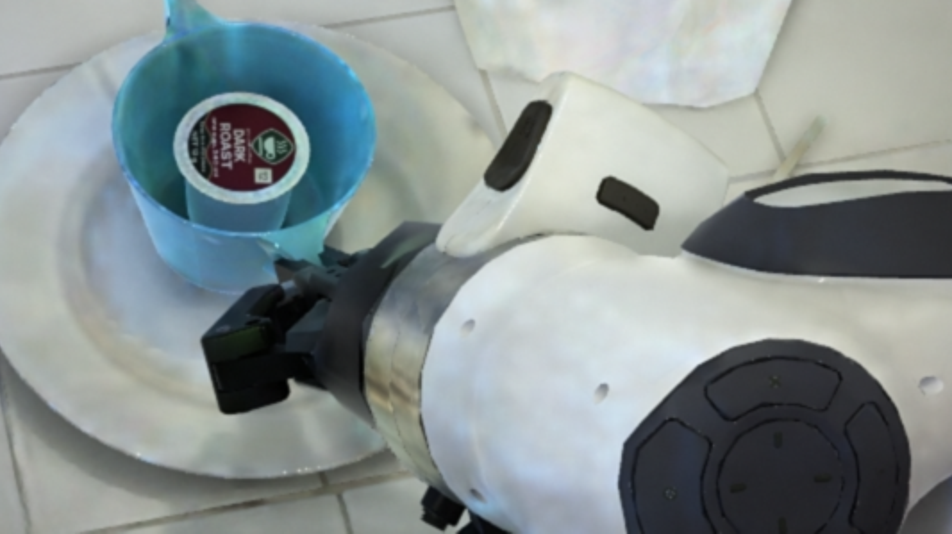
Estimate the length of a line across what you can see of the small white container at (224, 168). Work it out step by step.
Physical size ≈ 4.8 cm
Edge pixels: (177, 162), (306, 162)
Size in the image = 306 − 177 = 129 px
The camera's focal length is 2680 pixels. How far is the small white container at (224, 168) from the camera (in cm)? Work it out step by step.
Distance from the camera = focal length × physical size ÷ size in the image = 2680 × 4.8 ÷ 129 = 99.7 cm
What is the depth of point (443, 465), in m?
0.75
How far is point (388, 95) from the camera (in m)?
1.09
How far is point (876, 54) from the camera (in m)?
1.15
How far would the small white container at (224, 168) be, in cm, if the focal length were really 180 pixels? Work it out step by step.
Distance from the camera = focal length × physical size ÷ size in the image = 180 × 4.8 ÷ 129 = 6.7 cm
